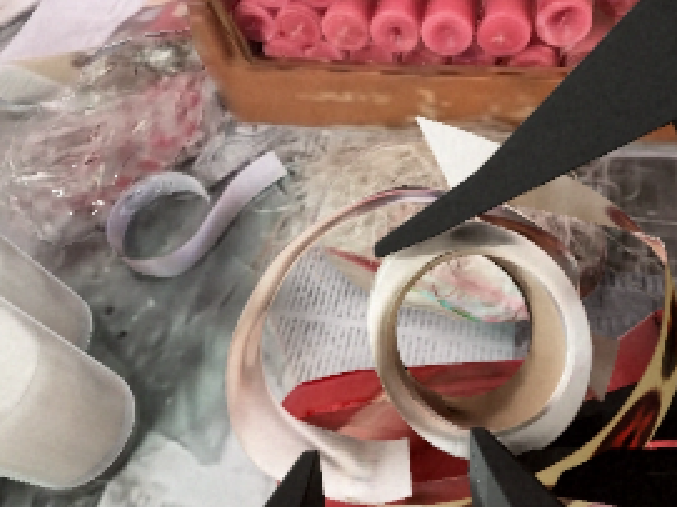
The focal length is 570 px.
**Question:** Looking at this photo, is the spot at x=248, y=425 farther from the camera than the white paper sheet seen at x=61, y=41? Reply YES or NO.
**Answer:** NO

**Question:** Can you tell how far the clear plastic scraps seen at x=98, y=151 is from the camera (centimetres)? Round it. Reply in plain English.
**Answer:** I'd estimate 45 cm.

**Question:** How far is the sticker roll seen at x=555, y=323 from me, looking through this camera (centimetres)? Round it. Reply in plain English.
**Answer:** Depth: 14 cm.

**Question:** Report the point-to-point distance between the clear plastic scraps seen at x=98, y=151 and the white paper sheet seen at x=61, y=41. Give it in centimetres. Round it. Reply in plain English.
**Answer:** Around 22 cm, point to point.

